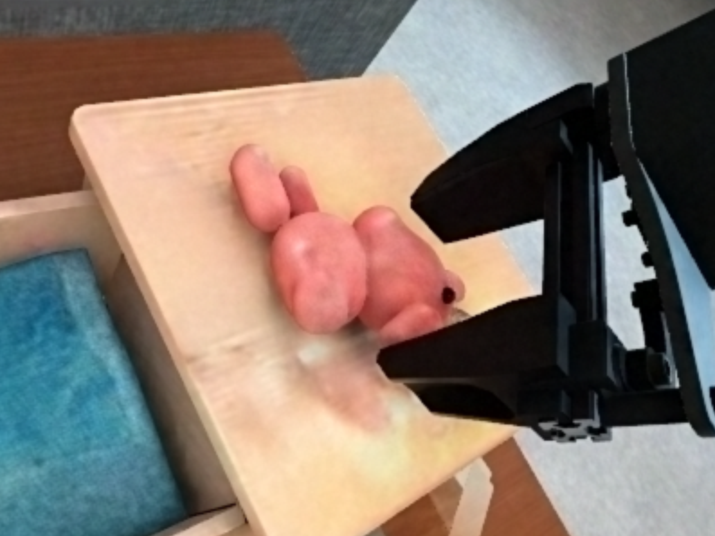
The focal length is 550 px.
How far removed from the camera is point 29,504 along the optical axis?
0.138 m

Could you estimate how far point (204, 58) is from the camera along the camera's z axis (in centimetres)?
35.9

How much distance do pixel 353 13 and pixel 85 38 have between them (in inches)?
8.45

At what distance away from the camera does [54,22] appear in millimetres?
296

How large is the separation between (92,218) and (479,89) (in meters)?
1.951

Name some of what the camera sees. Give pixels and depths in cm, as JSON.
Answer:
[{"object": "pink plush toy", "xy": [377, 274], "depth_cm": 17.1}]

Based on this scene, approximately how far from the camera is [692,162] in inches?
4.36

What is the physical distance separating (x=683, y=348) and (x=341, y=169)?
0.135 meters

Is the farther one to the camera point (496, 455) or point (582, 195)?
point (496, 455)

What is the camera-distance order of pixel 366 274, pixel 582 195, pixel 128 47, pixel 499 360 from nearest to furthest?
pixel 499 360 < pixel 582 195 < pixel 366 274 < pixel 128 47

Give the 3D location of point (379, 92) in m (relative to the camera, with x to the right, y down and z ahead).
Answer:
(0.005, -0.073, 0.253)

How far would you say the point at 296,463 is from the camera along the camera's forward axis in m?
0.149

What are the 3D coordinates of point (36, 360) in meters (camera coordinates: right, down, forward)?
(-0.107, 0.030, 0.162)

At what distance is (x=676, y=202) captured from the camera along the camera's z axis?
0.118 m

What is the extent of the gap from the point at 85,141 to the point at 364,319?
10.3 cm

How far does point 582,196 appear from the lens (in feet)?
0.494

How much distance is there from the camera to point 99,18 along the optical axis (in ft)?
1.027
